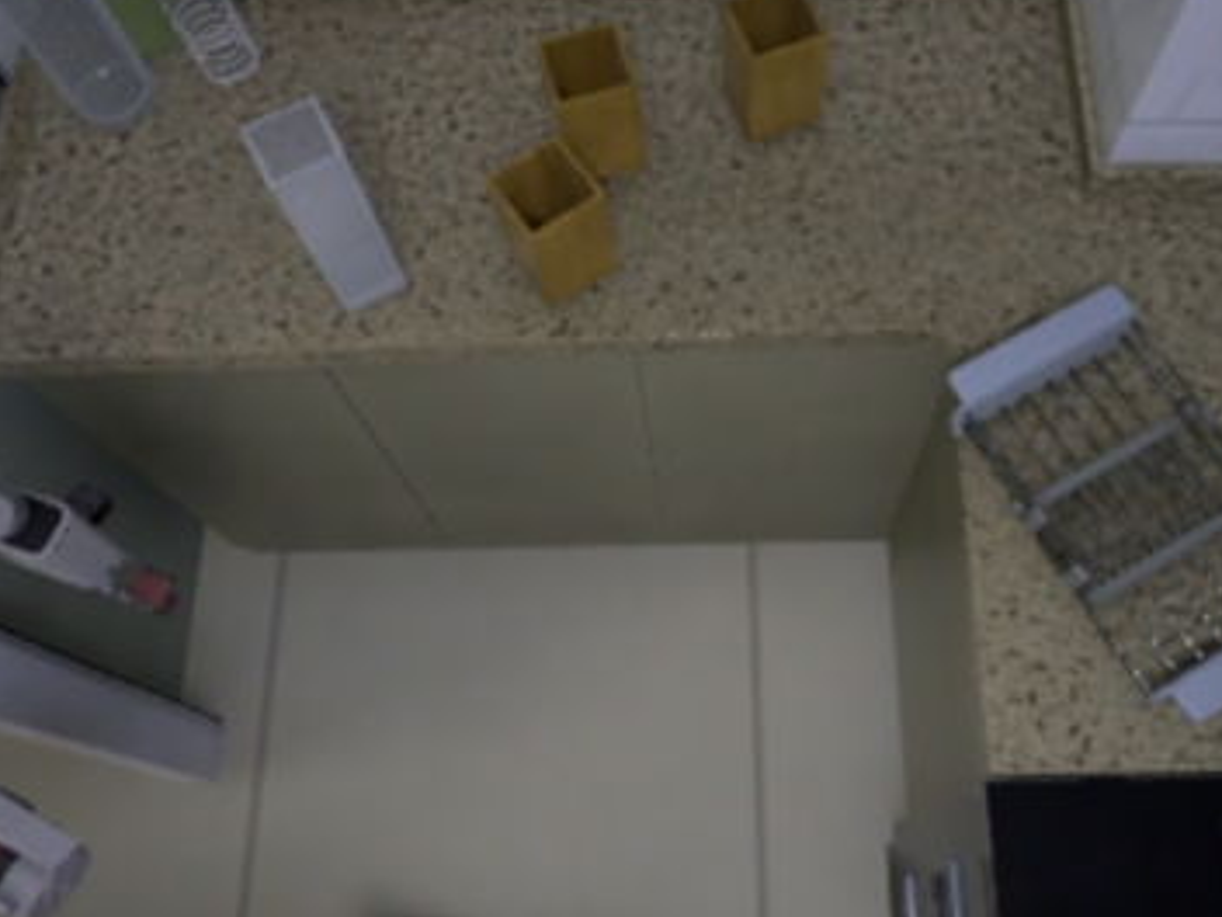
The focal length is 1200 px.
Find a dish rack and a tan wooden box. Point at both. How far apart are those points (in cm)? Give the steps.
Dish rack: pixel (1098, 324), depth ≈ 117.0 cm
Tan wooden box: pixel (529, 206), depth ≈ 124.8 cm
Gap in the image plane ≈ 58.0 cm
Depth gap = 124.8 - 117.0 = 7.8 cm
Total distance = sqrt(gap in the image plane^2 + depth gap^2) = sqrt(58.0^2 + 7.8^2) = 58.5 cm
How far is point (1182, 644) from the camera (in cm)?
114.0
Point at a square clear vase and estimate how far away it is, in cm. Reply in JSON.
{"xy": [321, 192], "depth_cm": 109.5}
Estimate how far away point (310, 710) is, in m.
1.962
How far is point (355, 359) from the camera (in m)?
1.289
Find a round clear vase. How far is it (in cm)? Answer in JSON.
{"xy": [64, 46], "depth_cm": 124.0}
